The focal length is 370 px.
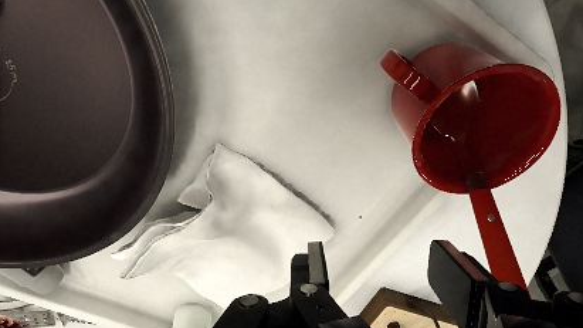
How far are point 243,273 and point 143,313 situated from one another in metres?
0.15

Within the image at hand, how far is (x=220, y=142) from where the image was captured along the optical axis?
0.32 meters

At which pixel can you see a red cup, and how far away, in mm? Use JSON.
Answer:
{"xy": [495, 148], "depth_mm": 271}

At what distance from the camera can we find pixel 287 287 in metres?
0.41

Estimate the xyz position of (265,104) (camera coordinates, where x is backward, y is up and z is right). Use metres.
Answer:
(-0.304, 0.048, -0.021)

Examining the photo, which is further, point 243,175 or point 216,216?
point 243,175

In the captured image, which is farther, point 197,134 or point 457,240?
point 457,240

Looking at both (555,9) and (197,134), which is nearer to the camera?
(197,134)

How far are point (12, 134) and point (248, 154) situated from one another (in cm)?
19.5

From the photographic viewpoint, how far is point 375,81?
0.30m

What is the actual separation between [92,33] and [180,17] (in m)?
0.06

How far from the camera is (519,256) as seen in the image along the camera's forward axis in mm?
402

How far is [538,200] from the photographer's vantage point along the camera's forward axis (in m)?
0.36

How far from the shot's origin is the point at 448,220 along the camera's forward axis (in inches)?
14.75

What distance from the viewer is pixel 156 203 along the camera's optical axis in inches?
13.79

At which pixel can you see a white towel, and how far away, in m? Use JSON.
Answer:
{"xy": [247, 217], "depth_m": 0.344}

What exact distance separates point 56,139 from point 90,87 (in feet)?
0.20

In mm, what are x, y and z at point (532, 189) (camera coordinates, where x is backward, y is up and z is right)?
(-358, -26, 236)

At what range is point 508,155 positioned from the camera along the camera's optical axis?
0.26 metres
